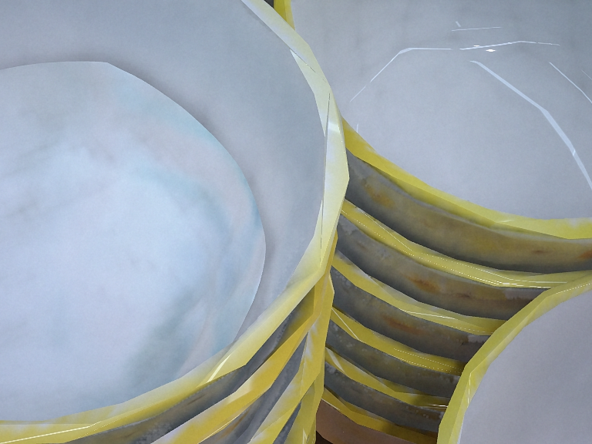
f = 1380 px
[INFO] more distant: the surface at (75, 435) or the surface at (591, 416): surface at (591, 416)
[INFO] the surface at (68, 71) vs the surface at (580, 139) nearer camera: surface at (68, 71)
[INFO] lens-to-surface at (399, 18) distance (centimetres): 37.2
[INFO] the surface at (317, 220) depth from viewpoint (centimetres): 24.8
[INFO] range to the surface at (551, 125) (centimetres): 37.2
